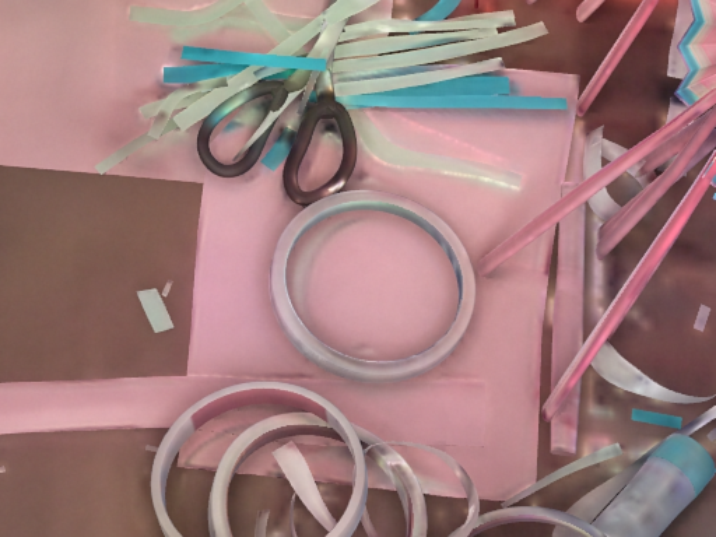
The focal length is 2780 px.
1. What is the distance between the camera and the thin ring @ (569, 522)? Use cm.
113.6 cm
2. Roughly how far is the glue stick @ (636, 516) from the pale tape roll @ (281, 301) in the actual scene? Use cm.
17.4 cm
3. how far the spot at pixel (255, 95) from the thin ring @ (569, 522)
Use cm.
24.0 cm
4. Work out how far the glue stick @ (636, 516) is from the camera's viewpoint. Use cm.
114.4 cm
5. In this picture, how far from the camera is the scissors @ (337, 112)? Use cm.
122.4 cm
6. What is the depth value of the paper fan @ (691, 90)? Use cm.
110.3 cm
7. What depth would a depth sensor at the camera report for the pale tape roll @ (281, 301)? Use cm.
117.7 cm
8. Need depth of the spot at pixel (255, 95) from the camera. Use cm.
122.5 cm
